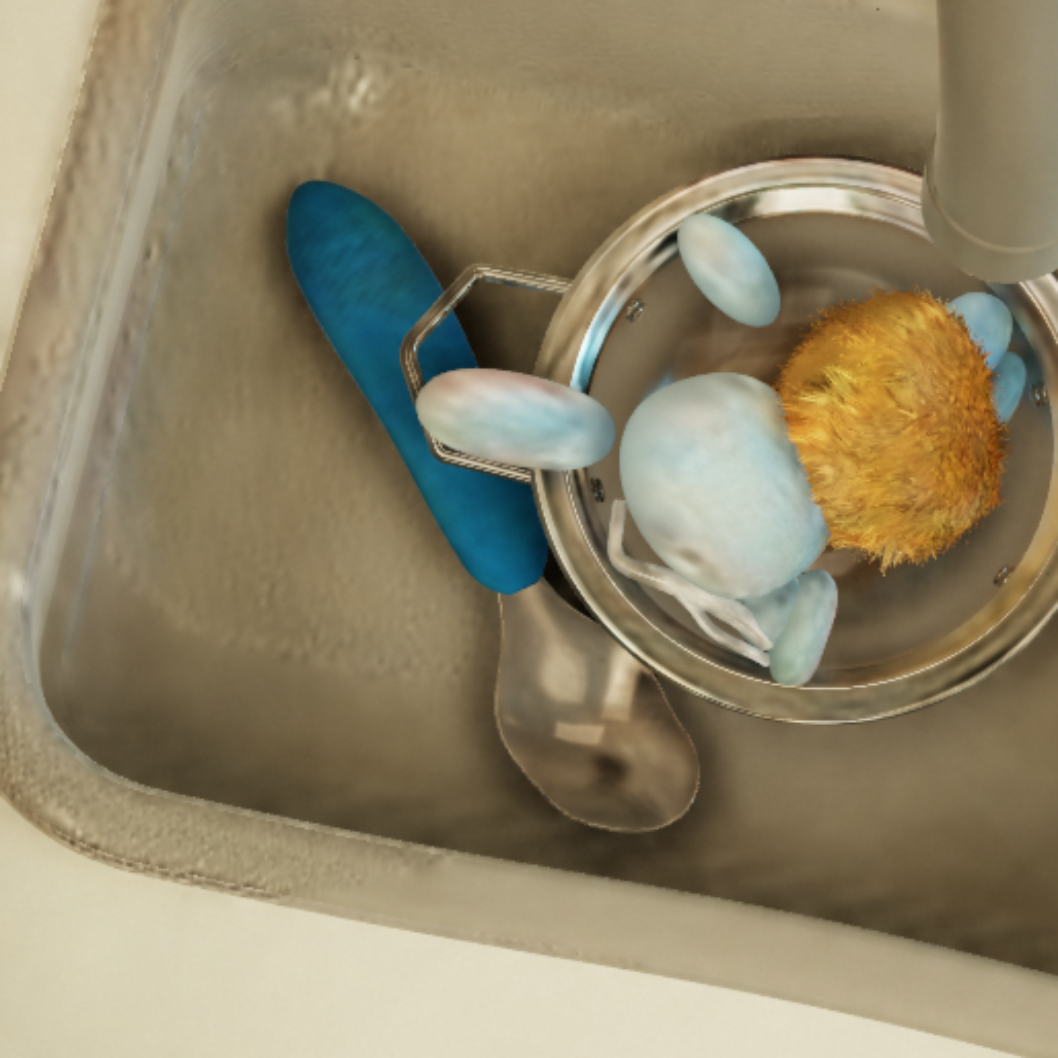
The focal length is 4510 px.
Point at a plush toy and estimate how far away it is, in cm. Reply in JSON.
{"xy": [797, 482], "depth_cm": 76.9}
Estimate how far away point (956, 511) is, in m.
0.78
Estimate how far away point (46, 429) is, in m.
0.74
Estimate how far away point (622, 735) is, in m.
0.81
